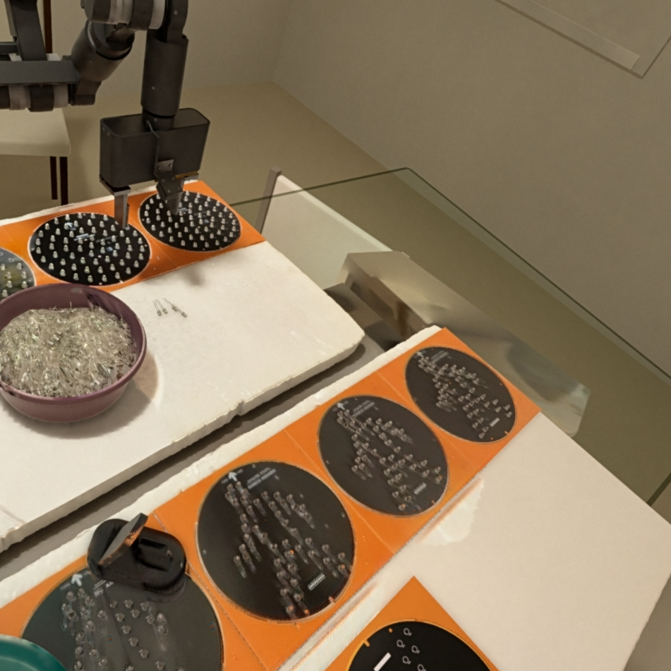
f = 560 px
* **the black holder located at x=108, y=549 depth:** 55.8 cm.
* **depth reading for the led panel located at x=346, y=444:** 76.4 cm.
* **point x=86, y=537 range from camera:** 57.3 cm.
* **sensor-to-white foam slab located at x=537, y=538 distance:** 76.7 cm.
